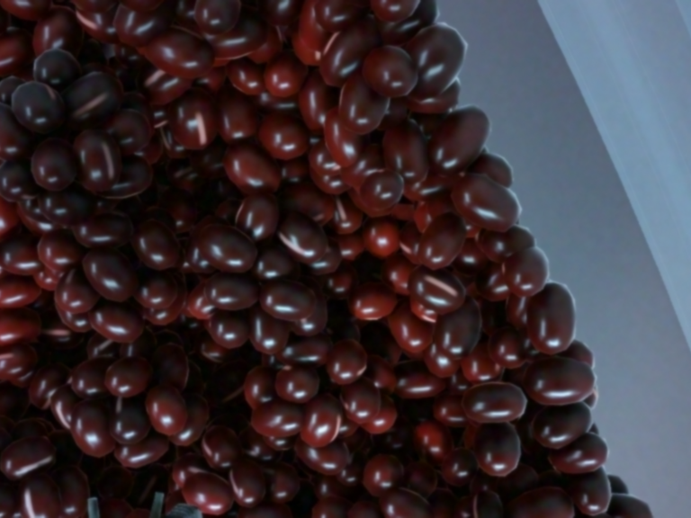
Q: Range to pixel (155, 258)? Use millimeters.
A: Around 115 millimeters.
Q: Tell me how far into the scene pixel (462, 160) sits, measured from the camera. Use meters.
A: 0.109 meters from the camera.
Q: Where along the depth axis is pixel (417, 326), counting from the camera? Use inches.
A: Roughly 4.9 inches.
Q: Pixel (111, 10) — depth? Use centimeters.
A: It's about 10.7 centimeters away.
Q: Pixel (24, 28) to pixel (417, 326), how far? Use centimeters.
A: They're about 6.2 centimeters apart.
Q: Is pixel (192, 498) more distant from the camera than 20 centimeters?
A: No
